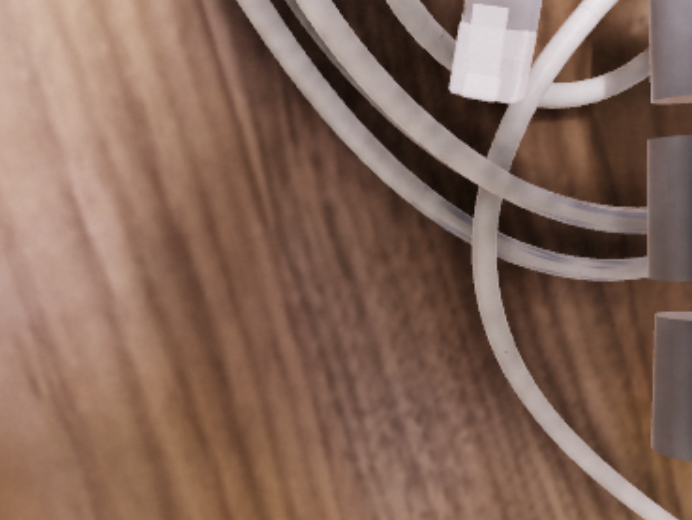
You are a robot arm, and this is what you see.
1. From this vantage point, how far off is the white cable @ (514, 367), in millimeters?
160
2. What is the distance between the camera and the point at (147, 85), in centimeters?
13.1
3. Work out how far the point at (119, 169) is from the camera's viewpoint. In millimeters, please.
132
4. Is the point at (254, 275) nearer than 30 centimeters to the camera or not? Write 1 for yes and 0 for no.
1
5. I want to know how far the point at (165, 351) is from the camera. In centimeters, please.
14.2
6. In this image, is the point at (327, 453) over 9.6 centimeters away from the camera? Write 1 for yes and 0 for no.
1
